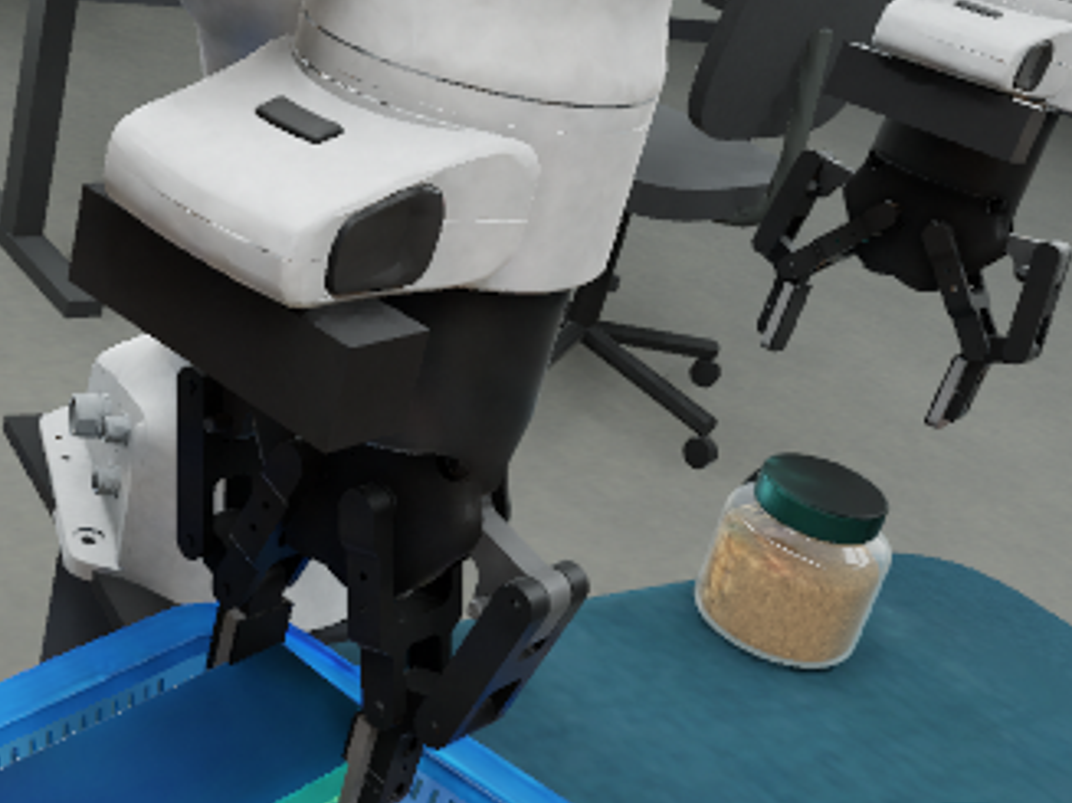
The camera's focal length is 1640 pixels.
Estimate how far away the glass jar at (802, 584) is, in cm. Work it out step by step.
Real span ≈ 9.0 cm
Edge pixels: (711, 539), (868, 617)
Span in the image = √((868 − 711)² + (617 − 539)²) = 175 px
Depth = focal length × real span / span in the image = 1640 × 9.0 / 175 = 84.3 cm
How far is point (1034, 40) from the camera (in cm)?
71.2
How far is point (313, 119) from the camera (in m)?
0.358
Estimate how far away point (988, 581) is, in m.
1.011
